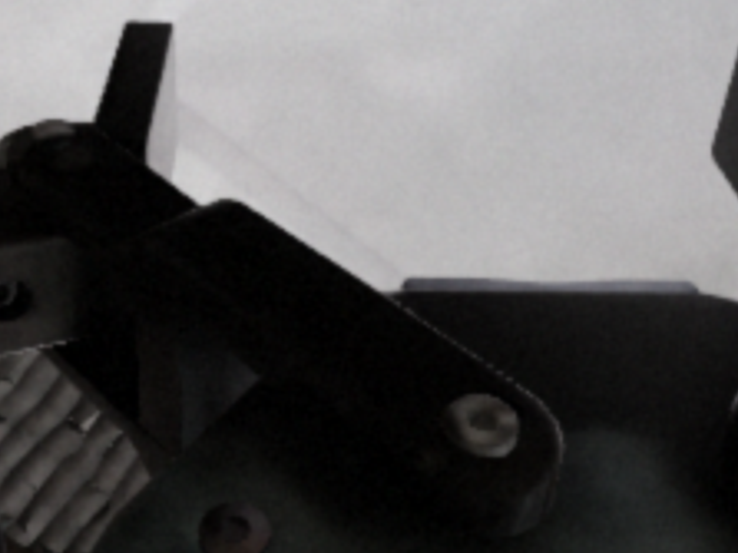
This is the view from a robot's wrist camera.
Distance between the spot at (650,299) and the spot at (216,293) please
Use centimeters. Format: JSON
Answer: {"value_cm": 4.3}
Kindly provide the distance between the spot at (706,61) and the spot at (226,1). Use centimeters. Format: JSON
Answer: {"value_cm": 14.6}
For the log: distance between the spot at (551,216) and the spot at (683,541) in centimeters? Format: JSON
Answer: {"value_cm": 27.9}
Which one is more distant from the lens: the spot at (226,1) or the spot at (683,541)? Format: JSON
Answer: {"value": "spot at (226,1)"}
